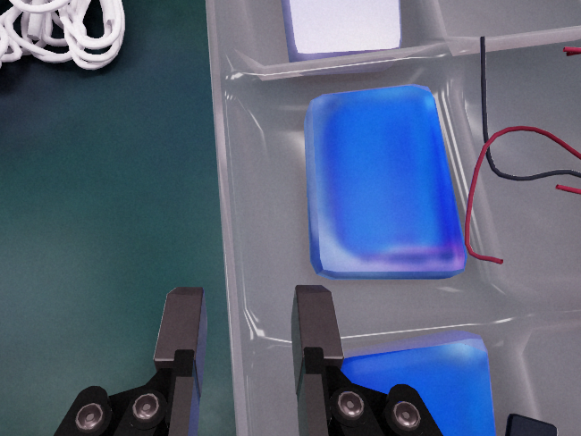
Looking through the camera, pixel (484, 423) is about 0.148 m away.
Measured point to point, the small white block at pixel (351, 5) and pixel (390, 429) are 0.157 m apart.
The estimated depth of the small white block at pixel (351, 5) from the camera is 0.176 m.
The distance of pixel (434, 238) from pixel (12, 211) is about 0.168 m.
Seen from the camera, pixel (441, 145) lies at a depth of 0.167 m.
